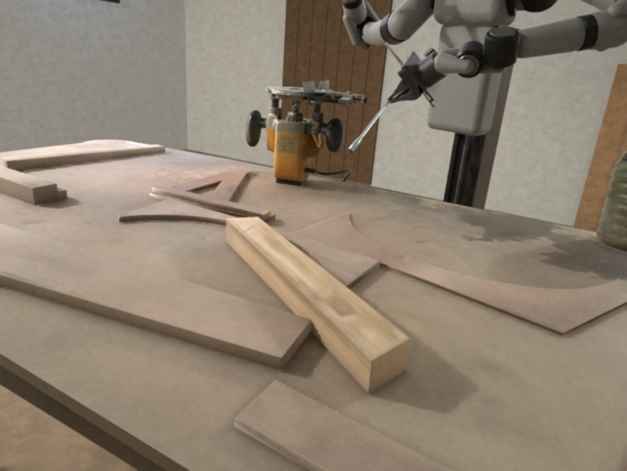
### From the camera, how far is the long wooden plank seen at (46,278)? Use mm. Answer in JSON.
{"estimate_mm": 682}

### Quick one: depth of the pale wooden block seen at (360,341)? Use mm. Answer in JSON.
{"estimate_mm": 538}

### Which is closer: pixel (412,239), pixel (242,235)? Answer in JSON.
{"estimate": "pixel (242,235)"}

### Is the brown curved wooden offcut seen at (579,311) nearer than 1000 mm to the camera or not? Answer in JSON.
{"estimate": true}

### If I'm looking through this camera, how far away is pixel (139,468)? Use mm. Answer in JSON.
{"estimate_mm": 538}

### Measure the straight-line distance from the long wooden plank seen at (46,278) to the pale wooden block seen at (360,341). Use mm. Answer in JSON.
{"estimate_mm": 458}

